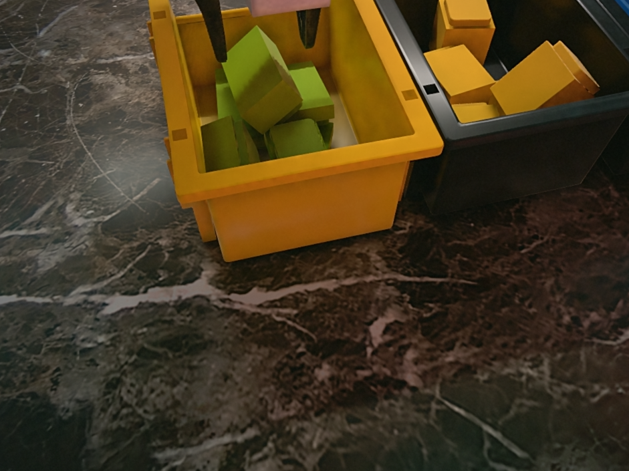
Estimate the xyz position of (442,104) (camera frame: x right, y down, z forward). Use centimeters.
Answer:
(6.1, -6.2, 25.6)

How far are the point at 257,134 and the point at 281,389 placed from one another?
151 mm

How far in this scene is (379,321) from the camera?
283 millimetres

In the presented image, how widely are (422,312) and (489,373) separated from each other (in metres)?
0.04

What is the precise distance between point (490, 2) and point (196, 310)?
0.29 m

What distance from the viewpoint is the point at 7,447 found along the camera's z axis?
0.818ft

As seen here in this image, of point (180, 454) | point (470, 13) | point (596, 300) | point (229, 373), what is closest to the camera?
point (180, 454)

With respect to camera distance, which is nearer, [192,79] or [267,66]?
[267,66]

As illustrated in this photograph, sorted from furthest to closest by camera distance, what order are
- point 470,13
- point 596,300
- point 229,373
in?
point 470,13 → point 596,300 → point 229,373

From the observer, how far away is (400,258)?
0.30 meters

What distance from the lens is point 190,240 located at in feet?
1.01

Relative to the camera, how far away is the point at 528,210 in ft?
1.05

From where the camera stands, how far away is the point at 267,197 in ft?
0.85

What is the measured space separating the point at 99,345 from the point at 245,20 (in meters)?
0.21

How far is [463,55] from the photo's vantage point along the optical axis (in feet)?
1.12

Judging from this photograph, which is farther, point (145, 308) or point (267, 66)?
point (267, 66)

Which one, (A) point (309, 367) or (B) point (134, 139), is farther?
(B) point (134, 139)

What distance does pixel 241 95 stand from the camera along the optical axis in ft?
1.02

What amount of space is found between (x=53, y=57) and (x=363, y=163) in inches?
10.77

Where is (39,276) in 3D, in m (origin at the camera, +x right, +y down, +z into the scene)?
(-0.148, 0.022, 0.296)

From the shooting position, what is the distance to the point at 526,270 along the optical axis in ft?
0.98

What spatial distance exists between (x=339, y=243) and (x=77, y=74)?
0.23 metres

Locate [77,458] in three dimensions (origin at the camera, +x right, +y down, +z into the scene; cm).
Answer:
(-10.7, 10.1, 24.7)
